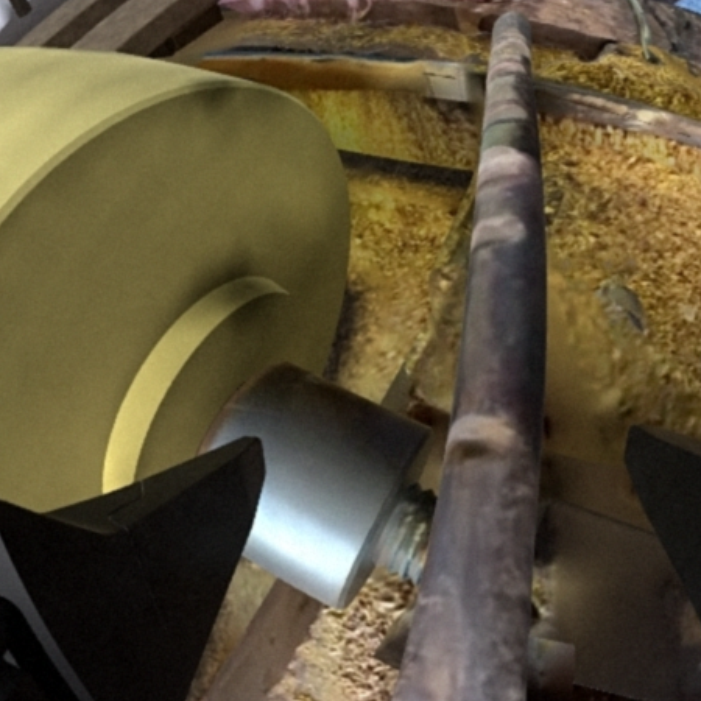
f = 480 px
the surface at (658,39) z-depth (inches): 16
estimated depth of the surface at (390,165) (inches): 31
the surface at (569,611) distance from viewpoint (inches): 6
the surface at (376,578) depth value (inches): 10
